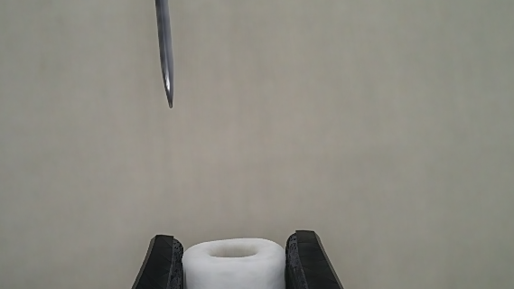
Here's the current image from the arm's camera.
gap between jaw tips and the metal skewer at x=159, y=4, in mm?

~54 millimetres

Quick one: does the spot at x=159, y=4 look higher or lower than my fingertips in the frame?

higher

